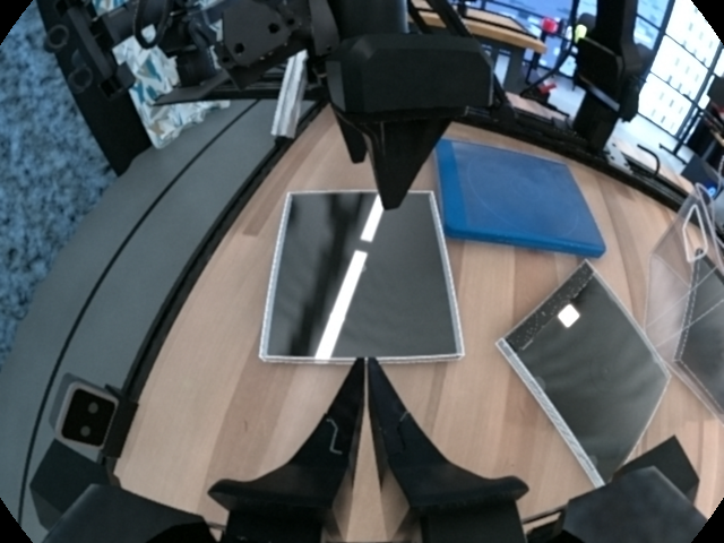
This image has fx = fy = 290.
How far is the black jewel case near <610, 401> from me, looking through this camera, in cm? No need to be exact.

14 centimetres from the camera.

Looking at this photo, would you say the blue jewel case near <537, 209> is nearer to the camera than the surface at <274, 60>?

no

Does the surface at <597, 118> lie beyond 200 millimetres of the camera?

yes

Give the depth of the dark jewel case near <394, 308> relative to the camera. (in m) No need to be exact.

Looks like 0.18 metres.

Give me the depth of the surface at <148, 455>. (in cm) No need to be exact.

13 centimetres.

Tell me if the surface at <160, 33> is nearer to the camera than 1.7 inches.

no

